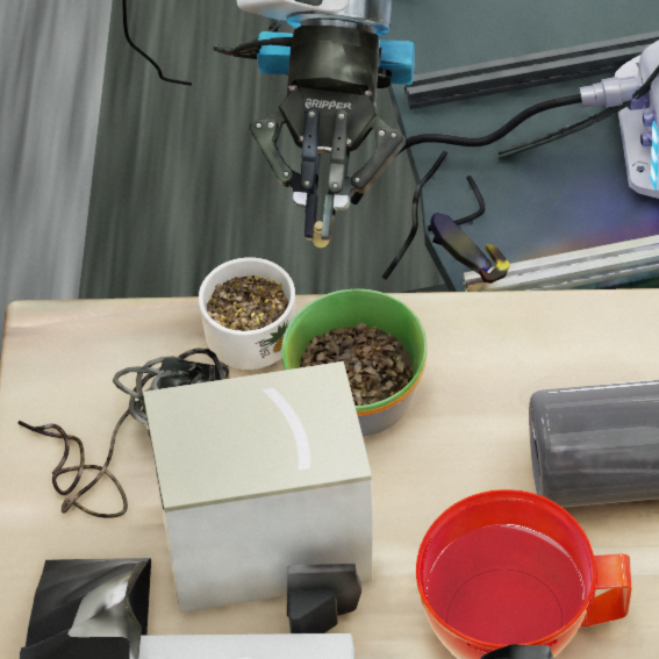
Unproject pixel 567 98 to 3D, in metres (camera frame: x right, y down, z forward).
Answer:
(0.229, -0.223, 2.572)

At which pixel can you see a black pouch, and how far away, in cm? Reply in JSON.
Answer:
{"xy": [98, 645], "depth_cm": 199.6}

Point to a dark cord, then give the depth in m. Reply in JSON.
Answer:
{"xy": [78, 494], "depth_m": 2.183}

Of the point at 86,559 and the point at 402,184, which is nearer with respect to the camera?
the point at 86,559

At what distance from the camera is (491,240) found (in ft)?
8.413

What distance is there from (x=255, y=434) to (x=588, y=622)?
12.01 inches

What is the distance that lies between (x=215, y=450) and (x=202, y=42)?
6.150ft

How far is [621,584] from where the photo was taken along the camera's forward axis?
2034 mm

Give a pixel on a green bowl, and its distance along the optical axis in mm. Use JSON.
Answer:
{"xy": [396, 320], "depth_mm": 2227}

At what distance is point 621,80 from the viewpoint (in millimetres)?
2566

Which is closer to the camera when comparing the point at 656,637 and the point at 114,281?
the point at 656,637

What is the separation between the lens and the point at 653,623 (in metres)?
2.094

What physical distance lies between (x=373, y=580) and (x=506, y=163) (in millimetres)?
624

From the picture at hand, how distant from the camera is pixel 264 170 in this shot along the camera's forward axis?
3.679 m

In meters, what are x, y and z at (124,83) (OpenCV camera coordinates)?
(-0.290, -0.349, 3.791)

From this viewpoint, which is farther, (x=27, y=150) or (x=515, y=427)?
(x=27, y=150)

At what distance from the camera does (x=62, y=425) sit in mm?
2234

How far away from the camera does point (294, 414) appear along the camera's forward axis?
6.703 ft

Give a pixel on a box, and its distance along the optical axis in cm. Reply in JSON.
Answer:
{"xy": [227, 518], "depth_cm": 202.1}

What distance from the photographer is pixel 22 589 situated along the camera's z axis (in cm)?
214.0

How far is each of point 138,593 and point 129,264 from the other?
151.1cm
